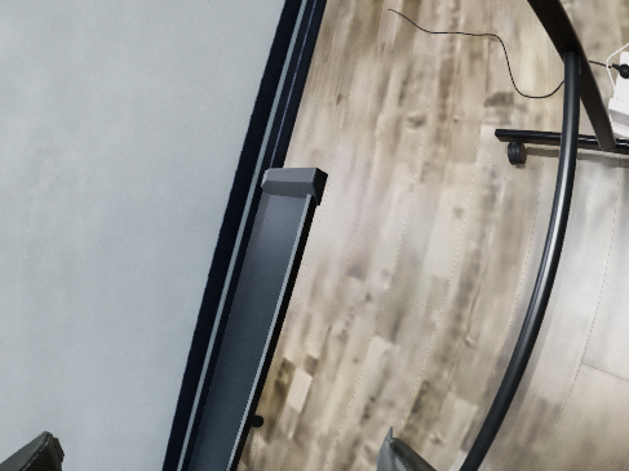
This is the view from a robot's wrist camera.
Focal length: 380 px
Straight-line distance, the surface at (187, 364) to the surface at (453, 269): 0.919 meters.
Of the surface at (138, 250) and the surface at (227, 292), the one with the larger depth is the surface at (227, 292).
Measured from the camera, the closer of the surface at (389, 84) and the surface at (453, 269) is the surface at (453, 269).
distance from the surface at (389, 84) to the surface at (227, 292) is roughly 1.309 meters
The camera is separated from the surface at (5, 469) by 0.053 meters.
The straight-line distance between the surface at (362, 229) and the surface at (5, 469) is 1.232 meters.
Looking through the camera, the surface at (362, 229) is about 1.261 meters away.
